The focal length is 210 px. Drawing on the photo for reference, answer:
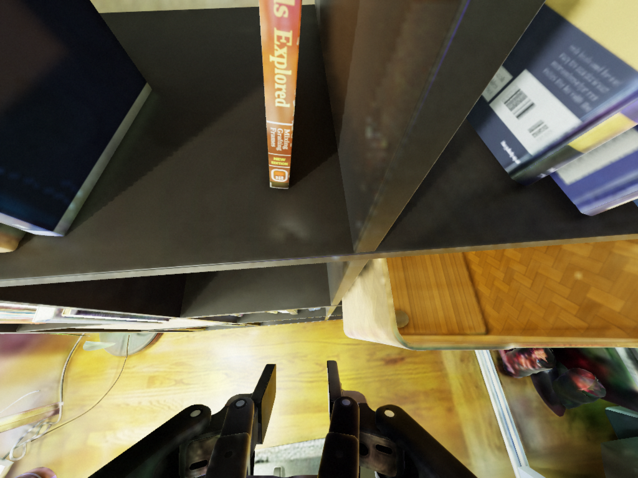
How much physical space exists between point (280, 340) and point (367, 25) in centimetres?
122.8

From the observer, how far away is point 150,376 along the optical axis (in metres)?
1.059

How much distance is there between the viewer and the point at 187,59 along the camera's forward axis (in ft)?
0.839

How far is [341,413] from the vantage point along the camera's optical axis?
93 mm

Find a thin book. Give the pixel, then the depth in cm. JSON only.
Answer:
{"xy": [284, 32], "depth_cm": 8.5}

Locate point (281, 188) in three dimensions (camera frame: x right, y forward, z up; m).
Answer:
(-0.032, 0.181, 0.043)

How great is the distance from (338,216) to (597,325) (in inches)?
14.92

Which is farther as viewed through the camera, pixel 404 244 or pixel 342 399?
pixel 404 244

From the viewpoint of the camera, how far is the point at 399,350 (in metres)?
1.101

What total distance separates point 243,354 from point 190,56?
1.194 m

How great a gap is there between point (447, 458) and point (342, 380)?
1163 millimetres

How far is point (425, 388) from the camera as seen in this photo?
1035mm

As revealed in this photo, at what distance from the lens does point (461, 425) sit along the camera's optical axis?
979 millimetres

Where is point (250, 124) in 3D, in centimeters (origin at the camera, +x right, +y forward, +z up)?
(-6.9, 21.2, 11.5)

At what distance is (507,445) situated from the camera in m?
0.944

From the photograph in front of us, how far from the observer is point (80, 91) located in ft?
0.548

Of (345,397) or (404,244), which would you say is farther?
(404,244)

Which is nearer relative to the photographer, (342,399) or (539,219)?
(342,399)
